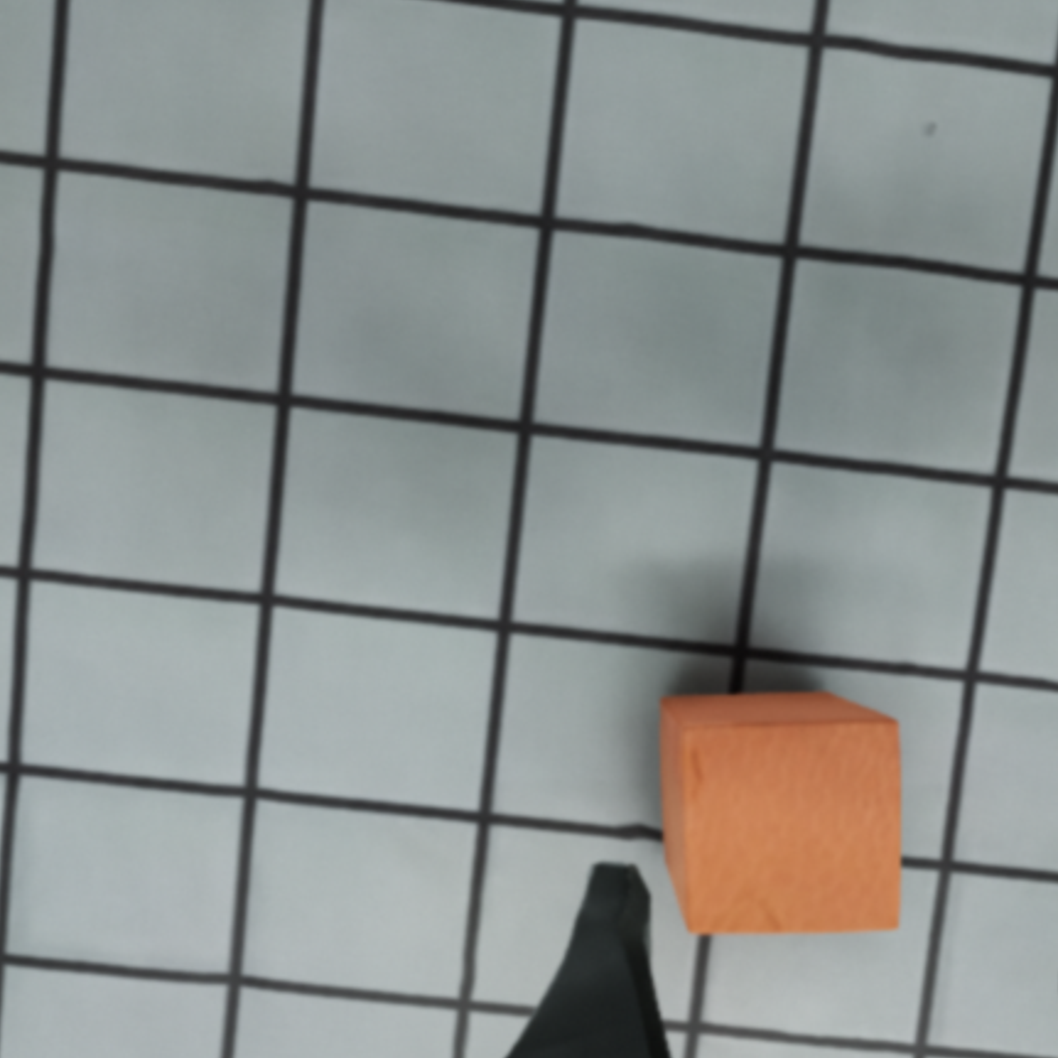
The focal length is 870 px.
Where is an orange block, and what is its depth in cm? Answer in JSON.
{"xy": [764, 855], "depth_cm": 14.1}
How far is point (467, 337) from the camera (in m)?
0.17
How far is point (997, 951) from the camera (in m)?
0.18
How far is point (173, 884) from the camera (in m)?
0.17
